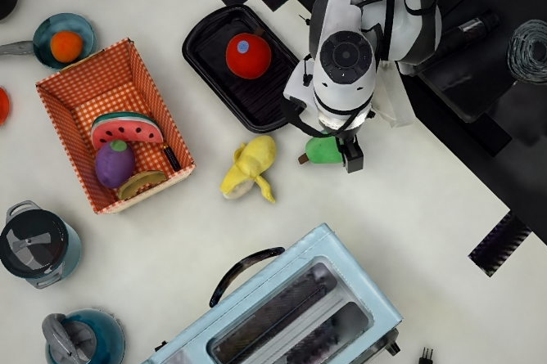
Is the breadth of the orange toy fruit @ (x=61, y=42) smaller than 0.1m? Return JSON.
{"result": true}
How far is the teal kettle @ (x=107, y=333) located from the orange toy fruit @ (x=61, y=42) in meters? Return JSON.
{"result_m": 0.53}
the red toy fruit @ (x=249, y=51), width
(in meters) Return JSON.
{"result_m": 0.08}
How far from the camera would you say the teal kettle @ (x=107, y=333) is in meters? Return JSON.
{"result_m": 1.23}
